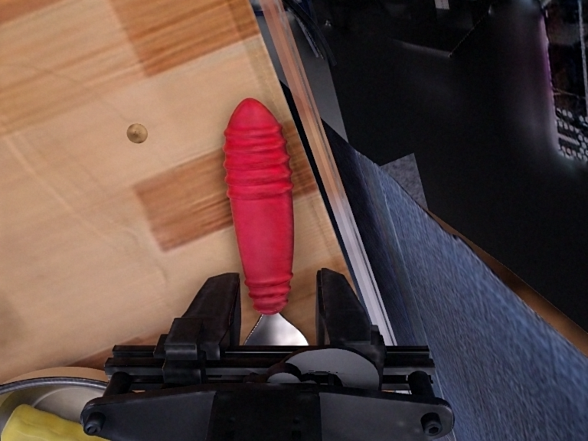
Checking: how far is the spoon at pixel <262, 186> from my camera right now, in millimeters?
It's 177 millimeters away.
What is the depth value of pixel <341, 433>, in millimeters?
Depth: 142 millimeters.
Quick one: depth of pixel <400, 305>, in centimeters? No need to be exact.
Maybe 26 centimeters.
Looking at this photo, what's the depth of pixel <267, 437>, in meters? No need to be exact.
Its depth is about 0.12 meters.
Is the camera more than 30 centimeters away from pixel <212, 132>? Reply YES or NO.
NO
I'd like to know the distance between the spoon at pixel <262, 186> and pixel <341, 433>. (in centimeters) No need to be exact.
~8 centimeters
